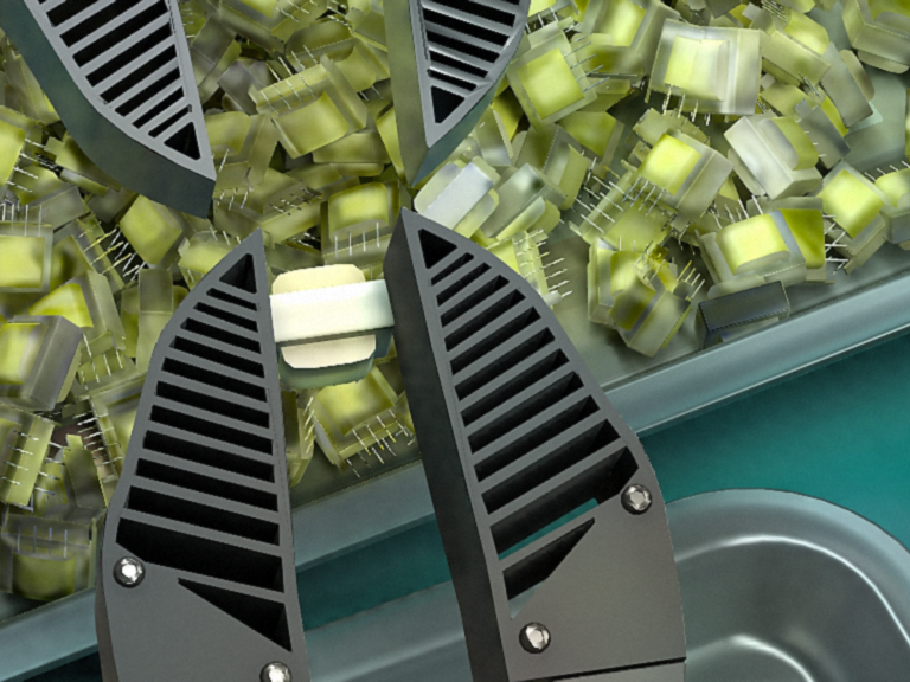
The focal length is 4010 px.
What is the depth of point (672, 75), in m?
0.815
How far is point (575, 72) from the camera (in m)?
0.818
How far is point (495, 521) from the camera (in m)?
0.486
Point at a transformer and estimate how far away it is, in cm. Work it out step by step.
Location: (346, 333)
Edges: (325, 266), (341, 384)
Apparent size = √((341 − 325)² + (384 − 266)²) = 119 px
True size ≈ 1.6 cm
Depth = focal length × true size / apparent size = 4010 × 1.6 / 119 = 53.9 cm
